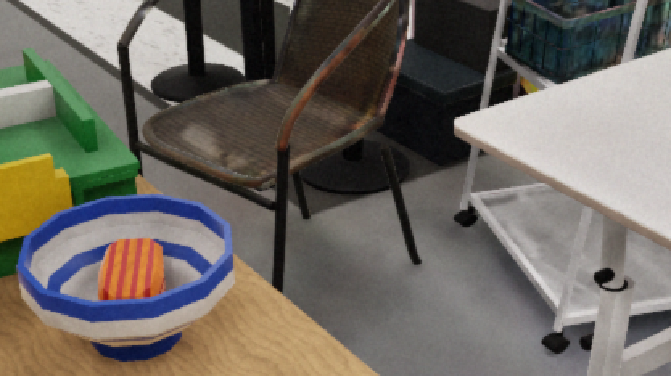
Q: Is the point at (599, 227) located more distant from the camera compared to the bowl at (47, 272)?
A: yes
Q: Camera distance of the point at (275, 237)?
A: 1.9 m
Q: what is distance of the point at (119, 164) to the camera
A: 0.7 m
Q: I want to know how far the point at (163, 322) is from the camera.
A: 0.5 m
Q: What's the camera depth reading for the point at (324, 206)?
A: 2.6 m
